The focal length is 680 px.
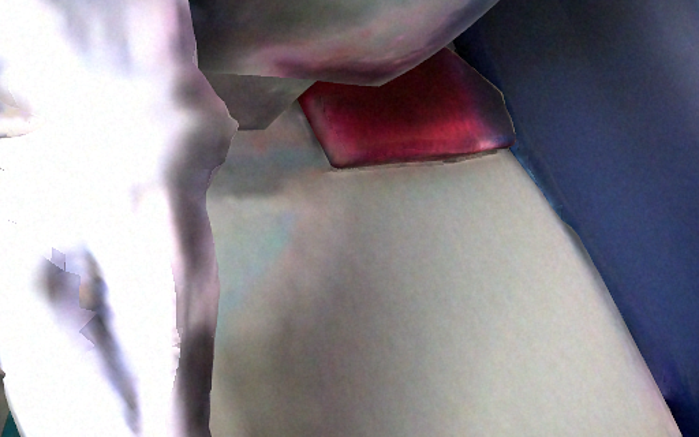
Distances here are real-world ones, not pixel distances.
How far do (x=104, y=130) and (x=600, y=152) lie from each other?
0.333 metres

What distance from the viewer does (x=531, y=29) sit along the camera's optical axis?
0.390 m

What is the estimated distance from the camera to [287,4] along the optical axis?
0.494 ft

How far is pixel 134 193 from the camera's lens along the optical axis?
0.113 m

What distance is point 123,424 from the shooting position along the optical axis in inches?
4.98

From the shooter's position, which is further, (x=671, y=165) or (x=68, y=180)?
(x=671, y=165)

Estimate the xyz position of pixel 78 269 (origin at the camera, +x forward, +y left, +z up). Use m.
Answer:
(0.123, 0.050, -0.009)

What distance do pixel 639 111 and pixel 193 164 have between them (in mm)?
387

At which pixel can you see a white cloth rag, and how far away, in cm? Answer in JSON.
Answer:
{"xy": [104, 376], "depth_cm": 12.5}

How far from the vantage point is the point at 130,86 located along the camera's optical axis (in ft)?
0.373

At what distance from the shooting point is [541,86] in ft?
1.223

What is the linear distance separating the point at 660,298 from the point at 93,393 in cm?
32.7

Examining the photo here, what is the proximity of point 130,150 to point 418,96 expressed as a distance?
187mm

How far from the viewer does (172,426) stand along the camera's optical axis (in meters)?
0.125

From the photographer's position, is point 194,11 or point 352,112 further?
point 352,112

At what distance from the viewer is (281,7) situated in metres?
0.151

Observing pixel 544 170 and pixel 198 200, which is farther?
pixel 544 170

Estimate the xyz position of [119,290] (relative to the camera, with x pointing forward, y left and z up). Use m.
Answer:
(0.122, 0.042, -0.013)
